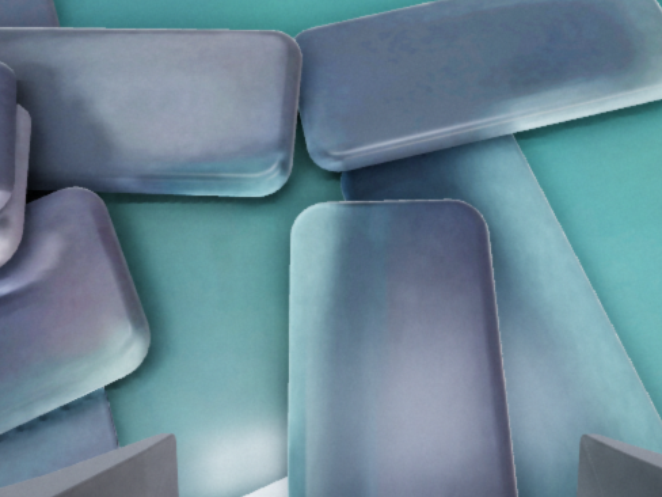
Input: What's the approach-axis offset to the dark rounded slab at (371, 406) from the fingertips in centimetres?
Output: 4.2 cm.
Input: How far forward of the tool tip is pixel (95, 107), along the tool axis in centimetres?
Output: 8.8 cm.
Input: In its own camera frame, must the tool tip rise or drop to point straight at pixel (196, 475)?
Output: Down.
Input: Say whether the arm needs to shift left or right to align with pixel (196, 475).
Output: Left.
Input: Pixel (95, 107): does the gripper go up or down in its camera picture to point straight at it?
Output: Up.
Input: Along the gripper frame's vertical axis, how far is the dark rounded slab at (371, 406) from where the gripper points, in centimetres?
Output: 1.1 cm down.
